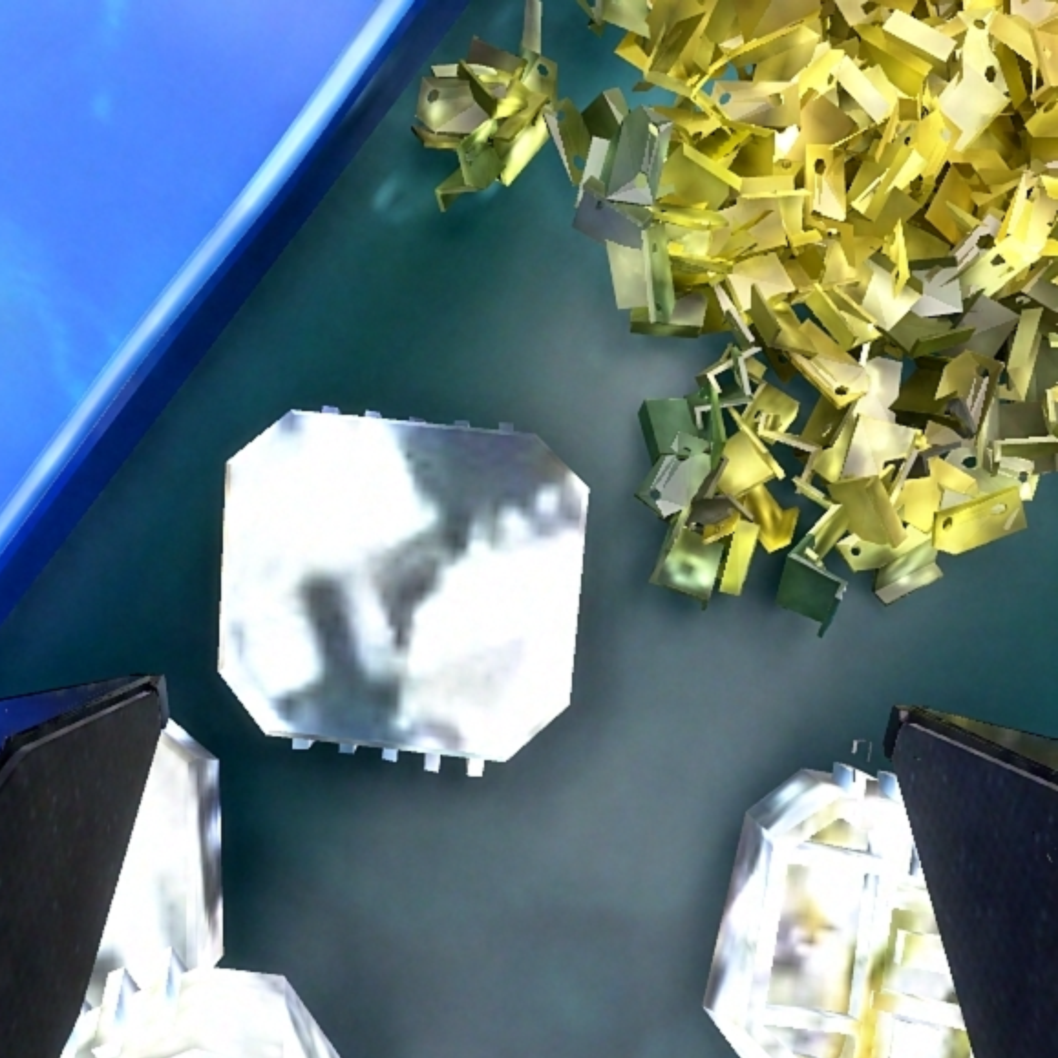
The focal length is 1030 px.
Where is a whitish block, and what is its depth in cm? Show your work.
Position in the image: (329, 532)
Opposite edges: (221, 574), (577, 607)
Apparent span = √((577 − 221)² + (607 − 574)²) = 358 px
True span ≈ 4.5 cm
Distance from the camera = focal length × true span ÷ apparent span = 1030 × 4.5 ÷ 358 = 12.9 cm
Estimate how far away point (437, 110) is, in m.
0.144
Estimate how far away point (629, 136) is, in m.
0.134
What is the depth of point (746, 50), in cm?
13.9
